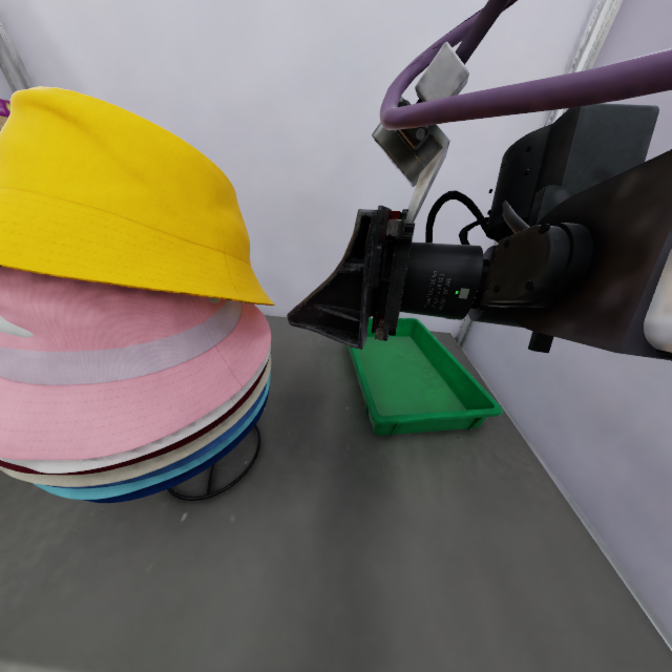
Of the beige hat located at [139, 471] and the point at [50, 611], which is a longer way from the camera? Answer in a sentence. -> Comparing the beige hat located at [139, 471] with the point at [50, 611], the object at greater depth is the point at [50, 611].
Which sits in front relative to the camera, the yellow hat located at [74, 209] or the black wire hat stand located at [172, 491]? Answer in a sentence. -> Looking at the yellow hat located at [74, 209] and the black wire hat stand located at [172, 491], the camera sits closer to the yellow hat.
depth from camera for the white hat located at [90, 463]
I need it in cm. Answer in a sentence. -> The distance between the lens and the white hat located at [90, 463] is 14 centimetres.
What's the range from the camera to the point at [144, 315]? I need it in cm. Answer in a sentence. -> The point at [144, 315] appears at a camera distance of 14 centimetres.
Looking at this photo, is the point at [401, 474] or the point at [223, 355] farther from where the picture was taken? Answer in a sentence. -> From the camera's viewpoint, the farther of the point at [401, 474] and the point at [223, 355] is the point at [401, 474].
Find the distance between the point at [625, 455] and the camera. I need it in cm. Answer in a sentence. -> Looking through the camera, the point at [625, 455] is about 32 centimetres away.
